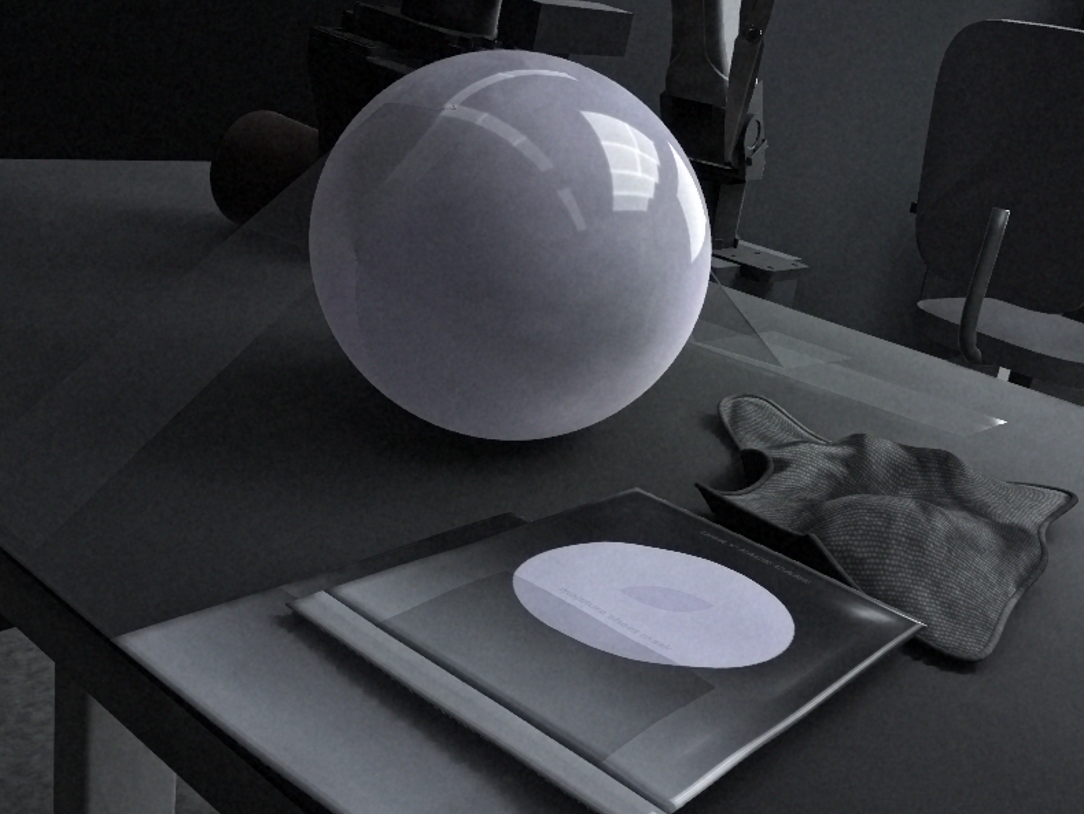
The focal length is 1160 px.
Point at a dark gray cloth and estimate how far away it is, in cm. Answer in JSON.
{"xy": [920, 541], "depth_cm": 42.6}
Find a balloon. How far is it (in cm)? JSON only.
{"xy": [509, 229], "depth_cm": 42.8}
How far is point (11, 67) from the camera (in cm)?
146.3
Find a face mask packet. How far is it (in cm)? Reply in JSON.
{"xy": [748, 641], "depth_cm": 35.1}
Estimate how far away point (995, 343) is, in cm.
249.5
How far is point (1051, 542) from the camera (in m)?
0.51
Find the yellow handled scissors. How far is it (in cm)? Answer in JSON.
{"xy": [749, 59], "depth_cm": 65.8}
